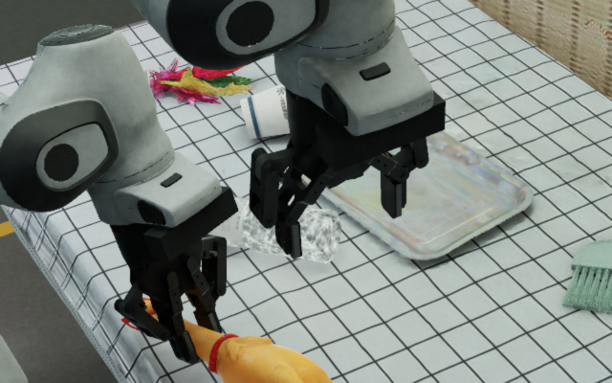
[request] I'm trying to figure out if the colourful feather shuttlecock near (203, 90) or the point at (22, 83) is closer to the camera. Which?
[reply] The point at (22, 83)
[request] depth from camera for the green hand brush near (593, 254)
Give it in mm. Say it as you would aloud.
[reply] One thousand four hundred twenty-one millimetres
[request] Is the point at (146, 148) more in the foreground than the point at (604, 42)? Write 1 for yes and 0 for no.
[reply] 1
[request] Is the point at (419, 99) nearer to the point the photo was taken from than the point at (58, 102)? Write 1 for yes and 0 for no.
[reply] 1
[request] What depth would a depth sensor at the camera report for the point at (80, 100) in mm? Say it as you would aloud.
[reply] One thousand one hundred twenty-four millimetres
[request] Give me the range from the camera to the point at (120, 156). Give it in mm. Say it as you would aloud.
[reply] One thousand one hundred sixty-two millimetres
